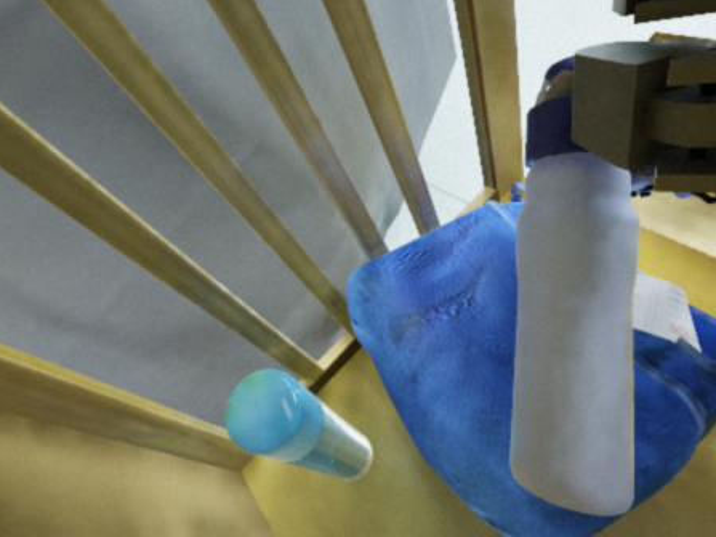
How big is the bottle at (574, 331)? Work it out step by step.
Real size ≈ 10.3 cm
Edges: (571, 509), (579, 152)
Size in pixels = √((579 - 571)² + (509 - 152)²) = 357 px
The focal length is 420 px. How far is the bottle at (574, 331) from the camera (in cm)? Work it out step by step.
Depth = focal length · real size / size in pixels = 420 · 10.3 / 357 = 12.1 cm
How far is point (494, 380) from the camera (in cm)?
22.9
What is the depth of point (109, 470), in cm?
21.5
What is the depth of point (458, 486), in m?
0.222
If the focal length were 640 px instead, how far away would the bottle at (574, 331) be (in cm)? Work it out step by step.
Depth = focal length · real size / size in pixels = 640 · 10.3 / 357 = 18.5 cm
